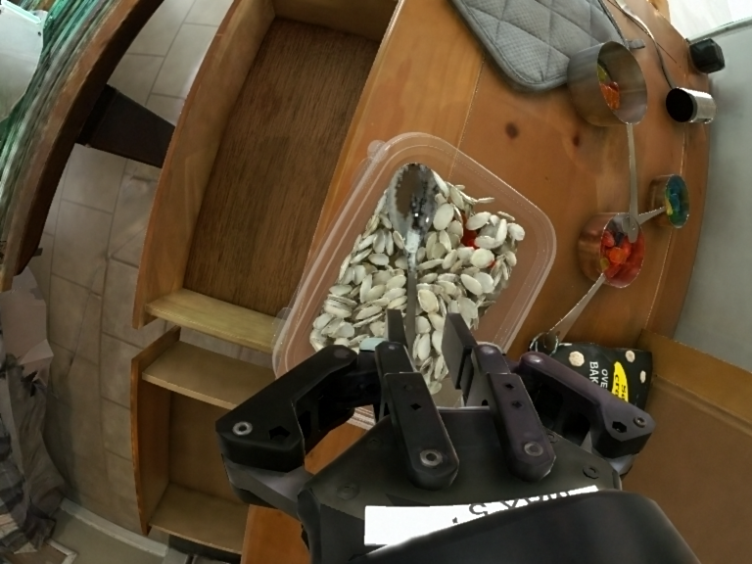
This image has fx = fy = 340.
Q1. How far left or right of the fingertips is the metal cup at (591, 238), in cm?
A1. 17.3 centimeters to the right, roughly.

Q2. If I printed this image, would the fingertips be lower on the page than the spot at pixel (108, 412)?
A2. No.

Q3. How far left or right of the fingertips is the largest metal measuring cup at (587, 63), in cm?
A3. 16.5 centimeters to the right, roughly.

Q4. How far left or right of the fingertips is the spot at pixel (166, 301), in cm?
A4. 30.8 centimeters to the left, roughly.

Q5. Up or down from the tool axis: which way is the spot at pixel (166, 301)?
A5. Go down.

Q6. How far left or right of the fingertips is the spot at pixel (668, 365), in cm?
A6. 30.3 centimeters to the right, roughly.

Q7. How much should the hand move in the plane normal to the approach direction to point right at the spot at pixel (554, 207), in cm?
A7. Move the gripper 14.1 centimeters to the right and 5.2 centimeters up.

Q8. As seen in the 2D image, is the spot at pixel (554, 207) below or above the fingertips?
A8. The spot at pixel (554, 207) appears above the fingertips in the 2D image.

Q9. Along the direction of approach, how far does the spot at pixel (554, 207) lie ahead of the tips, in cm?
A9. It's 13.2 centimeters.

